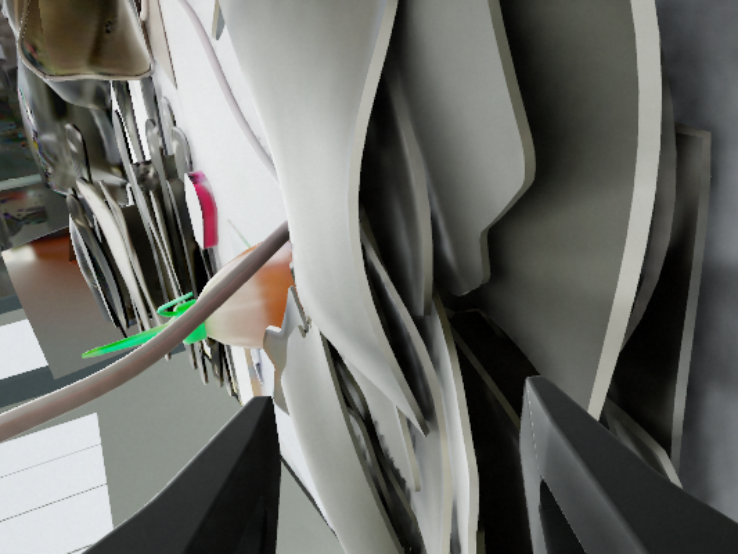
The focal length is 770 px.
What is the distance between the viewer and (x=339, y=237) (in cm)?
20.4

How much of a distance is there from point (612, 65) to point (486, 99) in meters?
0.027

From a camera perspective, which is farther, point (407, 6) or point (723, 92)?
point (407, 6)

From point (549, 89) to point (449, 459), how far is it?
11.4 centimetres

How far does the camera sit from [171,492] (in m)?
0.083

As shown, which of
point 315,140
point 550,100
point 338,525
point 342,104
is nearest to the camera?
point 550,100

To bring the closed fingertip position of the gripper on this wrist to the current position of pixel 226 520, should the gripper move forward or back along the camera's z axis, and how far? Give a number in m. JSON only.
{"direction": "back", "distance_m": 0.031}

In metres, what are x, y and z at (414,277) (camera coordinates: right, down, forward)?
(0.012, 0.000, 0.206)

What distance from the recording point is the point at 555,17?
141 mm

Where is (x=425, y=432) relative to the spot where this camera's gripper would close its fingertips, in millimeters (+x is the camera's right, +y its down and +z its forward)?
(12, 23, 105)

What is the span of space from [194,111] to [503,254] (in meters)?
0.604

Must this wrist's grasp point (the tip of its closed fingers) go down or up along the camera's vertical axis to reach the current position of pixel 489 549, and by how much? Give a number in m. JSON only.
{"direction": "down", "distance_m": 0.080}

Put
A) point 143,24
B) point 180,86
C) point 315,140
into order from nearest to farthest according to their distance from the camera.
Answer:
1. point 315,140
2. point 180,86
3. point 143,24

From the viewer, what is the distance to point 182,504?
3.15 inches

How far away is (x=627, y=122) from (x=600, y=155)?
0.035ft

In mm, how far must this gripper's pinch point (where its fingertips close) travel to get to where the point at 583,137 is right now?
68

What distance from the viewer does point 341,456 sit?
30.9 centimetres

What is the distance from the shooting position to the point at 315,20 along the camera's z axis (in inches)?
8.25

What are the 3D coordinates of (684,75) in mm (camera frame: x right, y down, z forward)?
(69, -44, 167)

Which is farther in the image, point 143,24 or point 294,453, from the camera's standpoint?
point 143,24

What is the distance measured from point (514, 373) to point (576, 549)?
0.153m

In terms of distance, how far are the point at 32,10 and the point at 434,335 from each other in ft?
3.046

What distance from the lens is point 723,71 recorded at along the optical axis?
157 mm

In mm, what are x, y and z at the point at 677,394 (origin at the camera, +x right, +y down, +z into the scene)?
(75, 28, 186)

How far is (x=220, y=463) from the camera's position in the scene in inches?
3.53

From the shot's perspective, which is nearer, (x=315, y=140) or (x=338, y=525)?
(x=315, y=140)

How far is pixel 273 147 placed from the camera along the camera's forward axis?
0.929ft
